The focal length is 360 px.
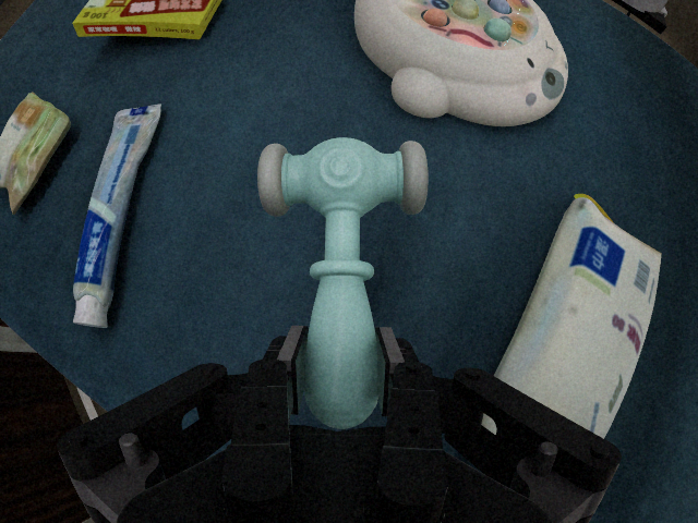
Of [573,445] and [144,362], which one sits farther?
[144,362]

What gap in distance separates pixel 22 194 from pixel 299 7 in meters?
0.339

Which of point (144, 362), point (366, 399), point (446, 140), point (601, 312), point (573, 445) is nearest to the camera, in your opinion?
point (573, 445)

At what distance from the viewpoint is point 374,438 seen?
7.7 centimetres

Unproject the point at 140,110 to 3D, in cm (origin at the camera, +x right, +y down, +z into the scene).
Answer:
(-19.1, -13.8, 27.4)

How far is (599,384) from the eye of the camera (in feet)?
0.603

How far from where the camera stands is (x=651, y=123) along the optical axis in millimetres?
294

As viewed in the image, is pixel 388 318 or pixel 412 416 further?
pixel 388 318

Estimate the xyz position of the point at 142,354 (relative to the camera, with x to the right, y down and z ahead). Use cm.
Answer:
(-15.5, 7.0, 23.6)

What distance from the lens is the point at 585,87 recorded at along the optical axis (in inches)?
11.80

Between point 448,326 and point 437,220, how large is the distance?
0.078 metres

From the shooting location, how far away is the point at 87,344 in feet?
0.775

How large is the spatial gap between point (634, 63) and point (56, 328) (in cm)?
70.1

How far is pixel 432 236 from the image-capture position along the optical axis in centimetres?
25.9

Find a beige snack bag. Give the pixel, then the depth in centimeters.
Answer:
(31, 156), 24.3 centimeters

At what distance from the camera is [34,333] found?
236 millimetres

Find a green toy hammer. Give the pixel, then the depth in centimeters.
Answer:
[352,192], 14.5 centimeters

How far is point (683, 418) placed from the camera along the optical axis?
222 mm

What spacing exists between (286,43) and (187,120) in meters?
0.121
